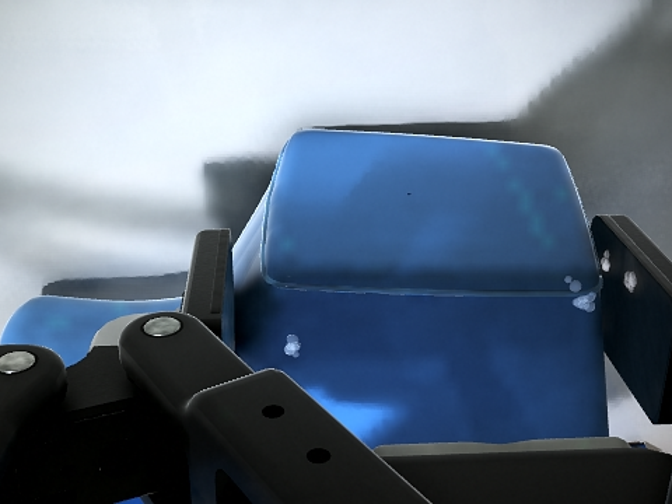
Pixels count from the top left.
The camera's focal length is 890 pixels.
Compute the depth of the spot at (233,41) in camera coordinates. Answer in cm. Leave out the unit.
16.8

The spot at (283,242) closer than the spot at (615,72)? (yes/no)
yes

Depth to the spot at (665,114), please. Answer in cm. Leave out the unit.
20.4

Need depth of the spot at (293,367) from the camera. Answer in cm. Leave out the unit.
15.7

